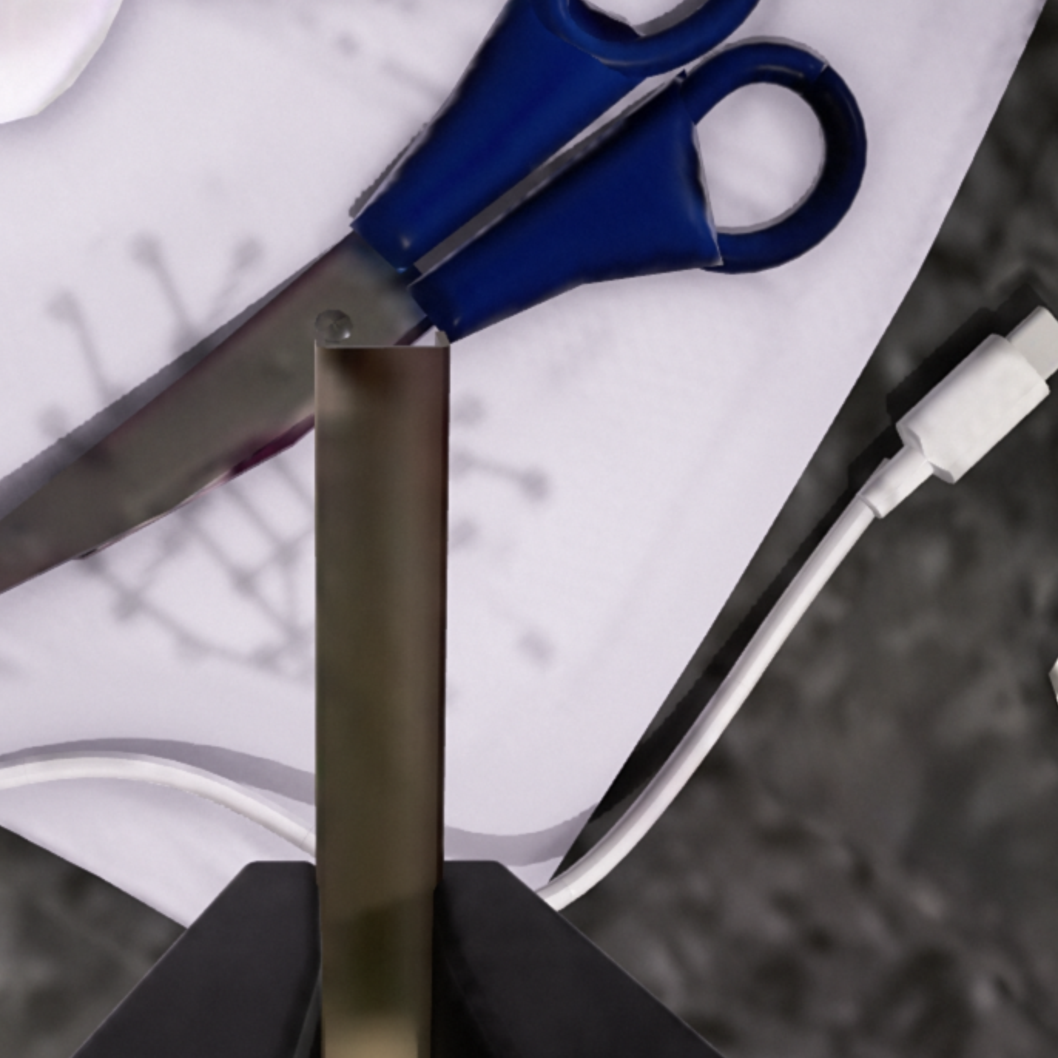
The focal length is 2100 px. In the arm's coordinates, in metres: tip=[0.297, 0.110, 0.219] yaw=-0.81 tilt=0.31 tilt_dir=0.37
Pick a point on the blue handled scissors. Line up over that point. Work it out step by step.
Blue handled scissors: pixel (555, 60)
Spot straight below the gripper: (178, 634)
Gap right in the picture ~ 0.047 m
Gap up in the picture ~ 0.073 m
Picture right, in the arm's axes = (cos(yaw), sin(yaw)) = (cos(-0.81), sin(-0.81)) = (0.689, -0.724)
Picture up, in the arm's axes = (-sin(yaw), cos(yaw)) = (0.724, 0.689)
Move = gap right * picture right + gap up * picture up = 0.047 * (0.689, -0.724) + 0.073 * (0.724, 0.689) = (0.085, 0.016) m
Goal = tip + move = (0.297, 0.110) + (0.085, 0.016) = (0.382, 0.126) m
Length of the move = sqrt(0.085**2 + 0.016**2) = 0.086 m
Lined up already (within 0.02 m)? 0.086 >= 0.02, so no
